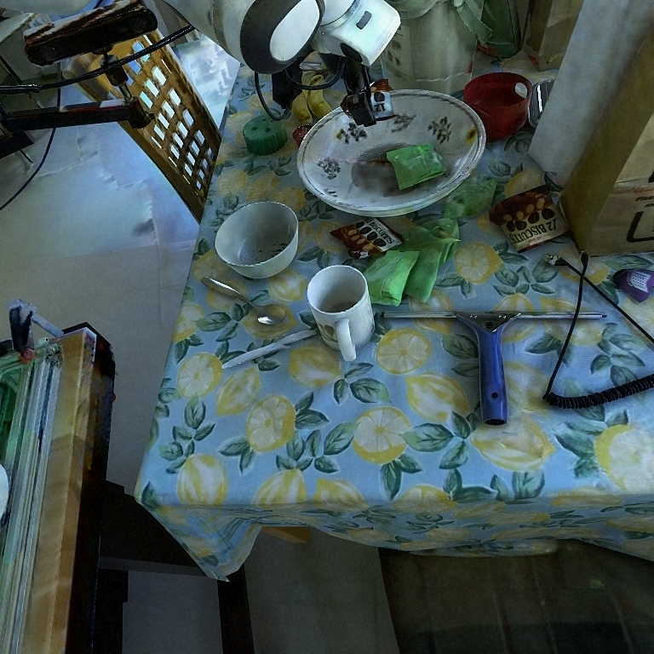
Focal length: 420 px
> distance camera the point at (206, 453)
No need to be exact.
58 centimeters
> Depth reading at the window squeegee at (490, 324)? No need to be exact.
57 centimeters
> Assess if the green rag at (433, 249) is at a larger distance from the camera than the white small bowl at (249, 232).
no
